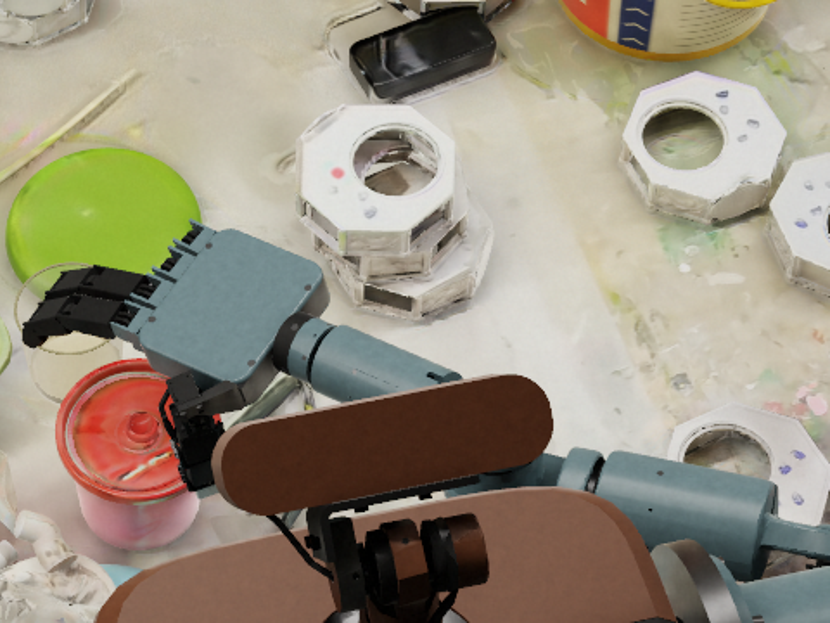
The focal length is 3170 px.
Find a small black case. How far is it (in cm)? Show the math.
Position in the image: (391, 78)
Edges: (356, 78), (489, 29)
Size in pixels = √((489 - 356)² + (78 - 29)²) = 142 px
Actual size ≈ 11.3 cm
Depth = focal length × actual size / size in pixels = 3170 × 11.3 / 142 = 252.3 cm
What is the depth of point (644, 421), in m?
2.33
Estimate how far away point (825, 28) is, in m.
2.54
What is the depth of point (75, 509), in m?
2.29
